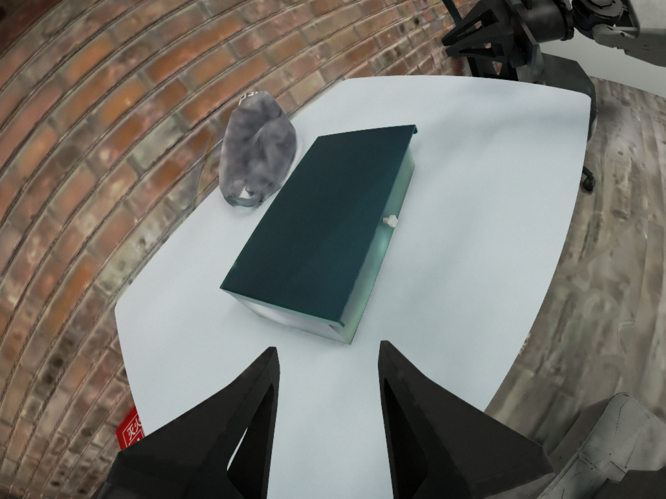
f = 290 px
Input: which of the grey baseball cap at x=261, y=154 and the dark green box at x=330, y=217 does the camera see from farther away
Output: grey baseball cap
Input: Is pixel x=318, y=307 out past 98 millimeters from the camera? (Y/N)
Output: Y.
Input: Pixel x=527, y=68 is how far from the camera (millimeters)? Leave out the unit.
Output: 793
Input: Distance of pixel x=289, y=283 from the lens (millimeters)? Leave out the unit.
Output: 235
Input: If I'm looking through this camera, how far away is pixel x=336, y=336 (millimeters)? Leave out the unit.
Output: 239
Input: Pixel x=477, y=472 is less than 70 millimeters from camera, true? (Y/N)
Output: Y.
